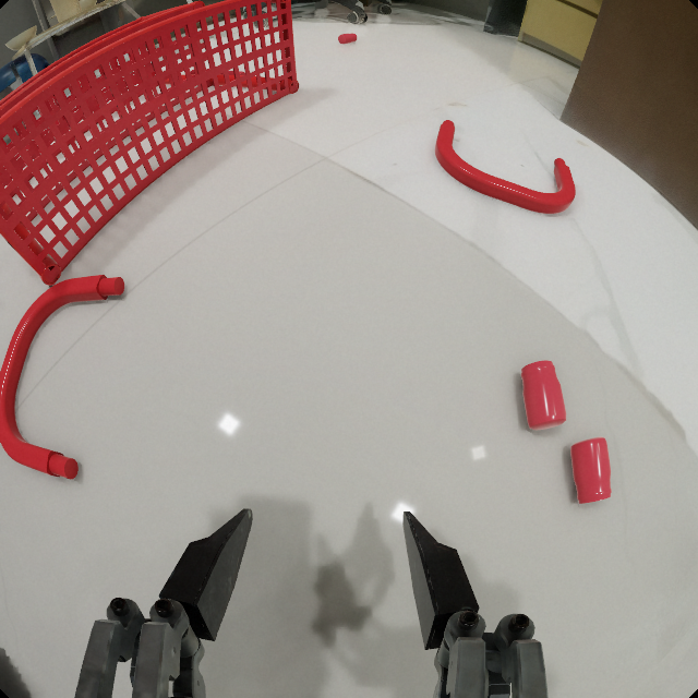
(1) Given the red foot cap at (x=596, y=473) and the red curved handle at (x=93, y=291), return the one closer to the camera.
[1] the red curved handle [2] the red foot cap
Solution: 2
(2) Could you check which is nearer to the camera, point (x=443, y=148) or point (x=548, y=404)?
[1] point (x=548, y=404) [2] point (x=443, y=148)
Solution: 1
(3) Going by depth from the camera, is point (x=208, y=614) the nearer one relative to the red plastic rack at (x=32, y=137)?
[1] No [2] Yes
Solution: 2
